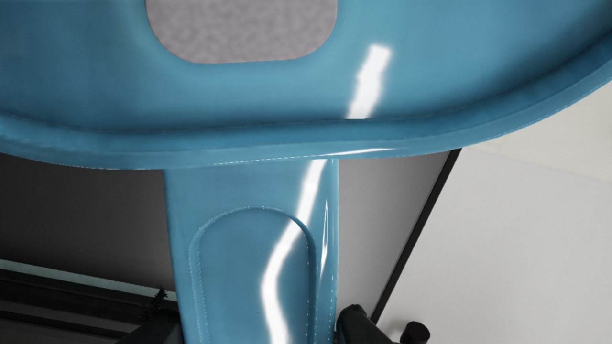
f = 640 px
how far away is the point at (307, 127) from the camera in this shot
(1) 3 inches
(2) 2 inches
(1) 3 inches
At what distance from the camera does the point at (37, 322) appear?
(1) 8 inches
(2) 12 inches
(2) 12 inches
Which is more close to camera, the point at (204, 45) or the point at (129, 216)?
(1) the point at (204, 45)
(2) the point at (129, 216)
(1) the point at (204, 45)
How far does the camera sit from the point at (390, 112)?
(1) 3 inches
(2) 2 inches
(1) 3 inches
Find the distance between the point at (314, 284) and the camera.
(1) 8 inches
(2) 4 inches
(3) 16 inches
(2) 4 inches
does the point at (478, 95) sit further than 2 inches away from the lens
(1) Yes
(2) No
(1) Yes
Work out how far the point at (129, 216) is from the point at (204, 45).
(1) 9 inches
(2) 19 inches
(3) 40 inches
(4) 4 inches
(1) 9 inches
